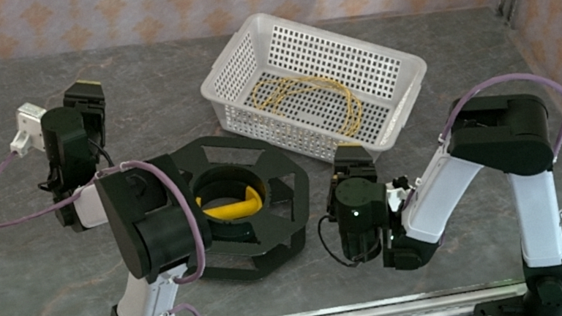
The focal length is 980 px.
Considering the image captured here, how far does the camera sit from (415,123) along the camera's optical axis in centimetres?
184.3

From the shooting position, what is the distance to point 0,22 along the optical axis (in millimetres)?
1836

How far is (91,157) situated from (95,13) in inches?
24.71

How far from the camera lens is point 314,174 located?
1.730 m

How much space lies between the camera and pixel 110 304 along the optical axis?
4.919 feet

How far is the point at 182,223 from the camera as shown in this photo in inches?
42.95

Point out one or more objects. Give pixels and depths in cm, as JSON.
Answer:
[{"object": "yellow cable", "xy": [343, 87], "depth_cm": 183.2}, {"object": "black cable reel", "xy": [257, 183], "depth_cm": 162.4}, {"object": "white plastic basket", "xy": [261, 51], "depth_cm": 190.3}]

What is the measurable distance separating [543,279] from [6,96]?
3.316 ft

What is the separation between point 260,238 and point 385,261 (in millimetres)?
204

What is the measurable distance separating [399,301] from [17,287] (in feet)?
1.966

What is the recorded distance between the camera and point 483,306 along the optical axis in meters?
1.527

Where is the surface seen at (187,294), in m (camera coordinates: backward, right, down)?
(-1.525, -0.145, 0.213)

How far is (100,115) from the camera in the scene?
1.413m

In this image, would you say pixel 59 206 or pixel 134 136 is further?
pixel 134 136

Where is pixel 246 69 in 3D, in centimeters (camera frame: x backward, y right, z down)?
(-186.3, -6.5, -16.7)

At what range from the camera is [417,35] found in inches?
80.04

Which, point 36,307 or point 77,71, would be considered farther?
point 77,71

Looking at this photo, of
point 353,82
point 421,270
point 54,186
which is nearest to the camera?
point 54,186
